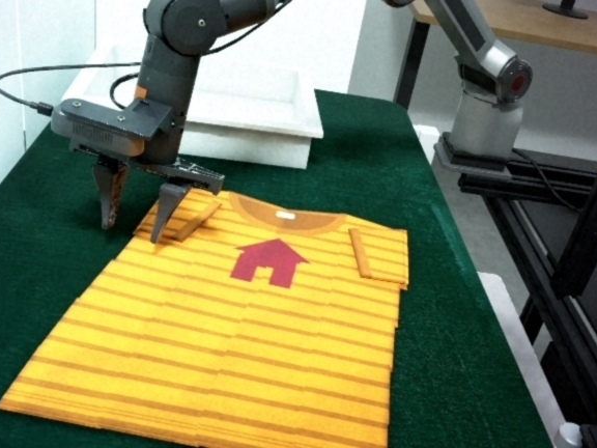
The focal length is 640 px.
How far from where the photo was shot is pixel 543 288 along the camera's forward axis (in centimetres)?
79.7

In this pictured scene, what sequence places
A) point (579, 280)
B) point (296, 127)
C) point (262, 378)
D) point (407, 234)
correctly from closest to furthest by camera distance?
point (262, 378)
point (579, 280)
point (407, 234)
point (296, 127)

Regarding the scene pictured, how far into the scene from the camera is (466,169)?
0.976 meters

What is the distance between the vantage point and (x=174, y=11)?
61.8 centimetres

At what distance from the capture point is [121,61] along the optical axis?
1.146 meters

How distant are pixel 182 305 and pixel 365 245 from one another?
25.7 centimetres

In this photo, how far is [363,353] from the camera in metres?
0.646

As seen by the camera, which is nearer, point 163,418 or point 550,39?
point 163,418

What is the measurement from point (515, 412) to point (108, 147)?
0.466 metres

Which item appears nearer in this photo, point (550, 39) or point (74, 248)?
point (74, 248)

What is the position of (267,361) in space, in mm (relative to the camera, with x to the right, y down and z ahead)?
(-29, 131, 615)

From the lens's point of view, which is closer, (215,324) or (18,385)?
(18,385)

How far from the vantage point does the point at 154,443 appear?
52.3 centimetres

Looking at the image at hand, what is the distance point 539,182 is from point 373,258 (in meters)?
0.376

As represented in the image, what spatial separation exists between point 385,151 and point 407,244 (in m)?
0.290

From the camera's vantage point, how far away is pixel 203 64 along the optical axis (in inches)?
45.53

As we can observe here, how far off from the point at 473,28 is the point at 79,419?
66.7 cm

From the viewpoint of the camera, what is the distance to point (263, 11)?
2.195 feet

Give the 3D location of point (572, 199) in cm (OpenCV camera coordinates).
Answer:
(43.5, -3.9, 100.3)

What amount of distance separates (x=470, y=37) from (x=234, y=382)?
55.6 cm

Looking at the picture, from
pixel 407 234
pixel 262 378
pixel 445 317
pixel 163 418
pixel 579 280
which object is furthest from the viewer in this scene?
pixel 407 234

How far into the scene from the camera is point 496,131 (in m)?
0.959

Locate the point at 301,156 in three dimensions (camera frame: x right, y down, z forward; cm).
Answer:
(0.4, -10.3, 97.8)
